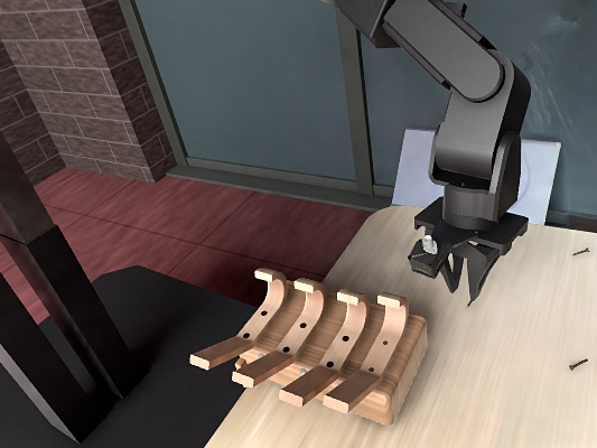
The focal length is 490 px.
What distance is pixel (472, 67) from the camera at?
approx. 43.6 centimeters

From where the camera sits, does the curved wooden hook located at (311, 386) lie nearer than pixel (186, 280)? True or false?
true

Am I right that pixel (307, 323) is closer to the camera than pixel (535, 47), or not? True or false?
true

